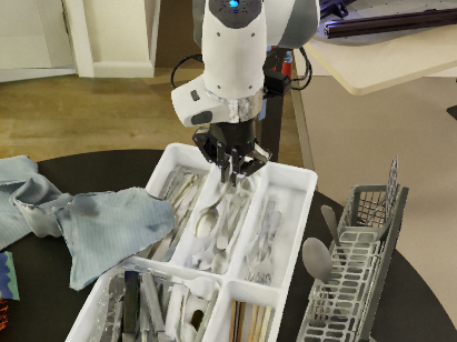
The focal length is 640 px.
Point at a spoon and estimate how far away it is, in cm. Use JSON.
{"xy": [208, 218], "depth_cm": 101.6}
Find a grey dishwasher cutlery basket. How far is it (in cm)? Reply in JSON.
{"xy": [363, 273], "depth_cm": 89.9}
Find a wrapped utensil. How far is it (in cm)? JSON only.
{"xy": [109, 302], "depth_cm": 97.0}
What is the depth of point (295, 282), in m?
1.065
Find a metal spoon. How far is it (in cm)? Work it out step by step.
Pixel: (313, 262)
Endpoints: (317, 238), (317, 278)
Span in the image = 278 - 238 = 40 px
True span ≈ 5.6 cm
Depth = focal length × true span / span in the image = 640 × 5.6 / 40 = 89.6 cm
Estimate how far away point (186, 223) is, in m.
1.124
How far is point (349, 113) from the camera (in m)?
2.559
